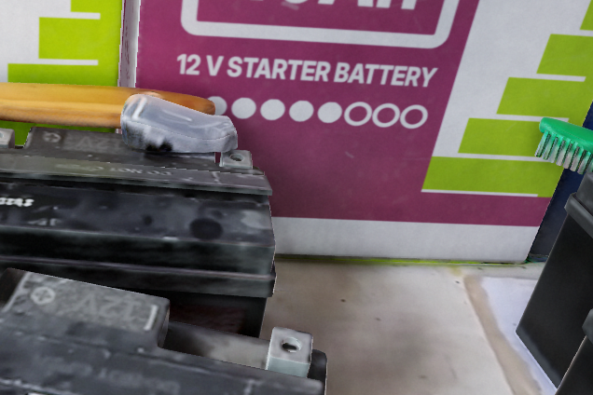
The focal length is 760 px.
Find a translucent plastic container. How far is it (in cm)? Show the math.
Position in the image: (159, 122)
Edge pixels: (120, 119), (236, 134)
Size in pixels = √((236 − 120)² + (134 − 119)²) = 117 px
Real size ≈ 4.5 cm
Depth = focal length × real size / size in pixels = 760 × 4.5 / 117 = 29.2 cm
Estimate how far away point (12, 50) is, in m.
0.306
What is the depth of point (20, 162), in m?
0.266
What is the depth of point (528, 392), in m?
0.317
